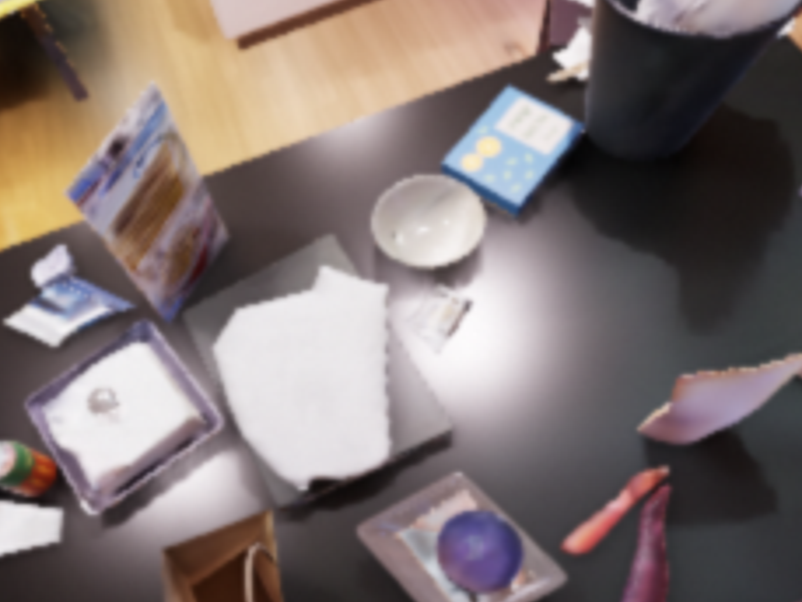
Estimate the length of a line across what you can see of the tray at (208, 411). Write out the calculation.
True size: about 23.4 cm
Edges: (56, 461), (187, 371)
Apparent size = sqrt((187 - 56)^2 + (461 - 371)^2) = 159 px
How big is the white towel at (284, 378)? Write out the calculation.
True size: about 23.8 cm
Edges: (221, 380), (388, 376)
Apparent size = sqrt((388 - 221)^2 + (380 - 376)^2) = 167 px
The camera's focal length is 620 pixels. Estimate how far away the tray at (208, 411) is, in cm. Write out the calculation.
Depth = focal length * true size / apparent size = 620 * 23.4 / 159 = 91.2 cm
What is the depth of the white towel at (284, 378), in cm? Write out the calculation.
Depth = focal length * true size / apparent size = 620 * 23.8 / 167 = 88.4 cm
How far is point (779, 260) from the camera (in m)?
0.904
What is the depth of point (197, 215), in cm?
96.4
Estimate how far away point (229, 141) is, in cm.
216.3
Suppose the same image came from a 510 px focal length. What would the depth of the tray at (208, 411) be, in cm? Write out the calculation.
Depth = focal length * true size / apparent size = 510 * 23.4 / 159 = 75.1 cm
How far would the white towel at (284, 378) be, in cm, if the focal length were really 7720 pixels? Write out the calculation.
Depth = focal length * true size / apparent size = 7720 * 23.8 / 167 = 1100.2 cm
